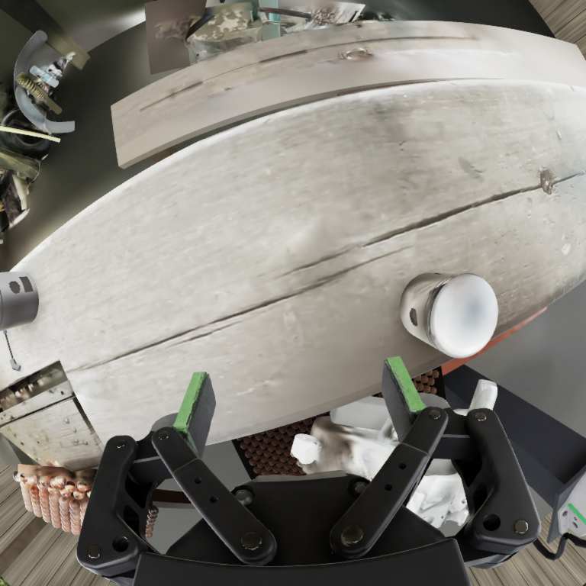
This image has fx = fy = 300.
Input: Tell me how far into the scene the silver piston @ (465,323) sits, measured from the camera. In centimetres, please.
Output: 19.9 centimetres.
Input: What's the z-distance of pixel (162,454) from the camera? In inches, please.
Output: 3.5 inches.
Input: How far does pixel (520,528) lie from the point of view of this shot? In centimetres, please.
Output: 4.6 centimetres.
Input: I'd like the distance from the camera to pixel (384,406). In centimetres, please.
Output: 54.7 centimetres.
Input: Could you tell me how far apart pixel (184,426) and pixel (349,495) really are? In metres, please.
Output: 0.069 metres.
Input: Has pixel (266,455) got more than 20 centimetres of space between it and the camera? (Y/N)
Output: Y.
